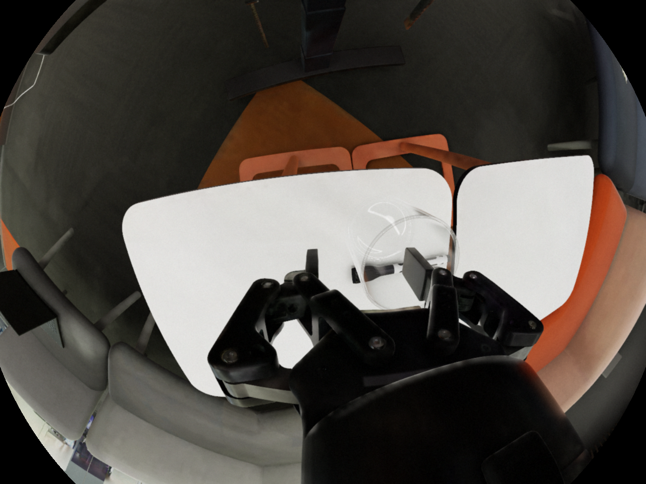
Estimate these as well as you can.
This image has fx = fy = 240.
Query: What's the camera depth reading for the surface at <521, 316>? Give it in cm.
Result: 7.8 cm
Query: Estimate depth: the surface at <128, 321>. Give it in cm.
Result: 102.1 cm
Query: Estimate the true distance between the surface at <324, 184> and the surface at <255, 70>. Give it in cm.
Result: 65.9 cm
Query: Need depth of the surface at <111, 372> from the camera. Give it in cm.
Result: 57.2 cm
Query: What's the camera's distance to the surface at <162, 162>? Give it in cm.
Result: 75.1 cm
